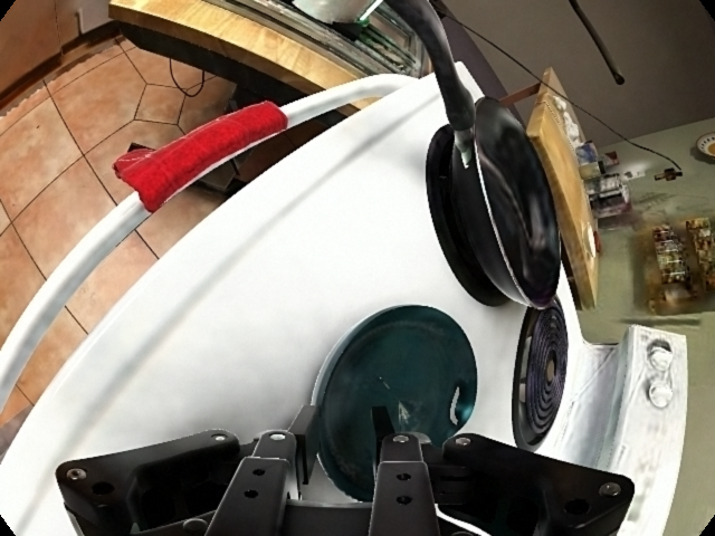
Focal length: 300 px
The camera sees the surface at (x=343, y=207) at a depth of 6.9 inches.
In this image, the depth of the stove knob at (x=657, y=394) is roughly 10.8 inches.
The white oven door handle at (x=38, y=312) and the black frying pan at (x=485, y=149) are 15.5 inches apart.
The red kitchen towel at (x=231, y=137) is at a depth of 7.4 inches.
